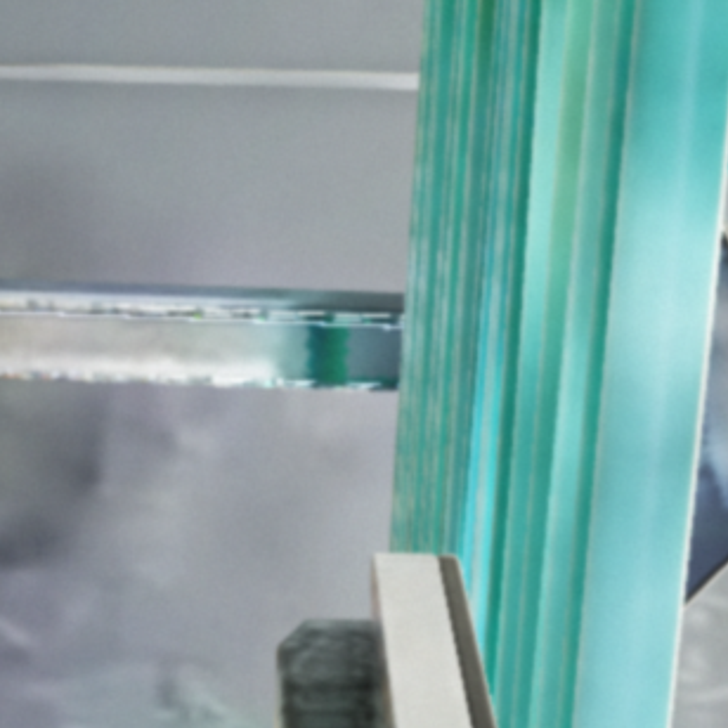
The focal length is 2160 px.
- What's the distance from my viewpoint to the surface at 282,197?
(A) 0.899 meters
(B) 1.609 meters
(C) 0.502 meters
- B
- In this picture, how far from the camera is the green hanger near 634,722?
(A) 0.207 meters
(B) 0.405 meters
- A
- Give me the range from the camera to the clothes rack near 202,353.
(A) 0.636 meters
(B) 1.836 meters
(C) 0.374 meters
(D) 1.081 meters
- A
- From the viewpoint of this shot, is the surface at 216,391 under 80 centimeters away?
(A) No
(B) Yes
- A
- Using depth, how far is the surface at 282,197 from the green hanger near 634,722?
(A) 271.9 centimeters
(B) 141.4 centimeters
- B
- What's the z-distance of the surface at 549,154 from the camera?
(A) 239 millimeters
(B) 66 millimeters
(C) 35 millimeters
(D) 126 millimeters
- A
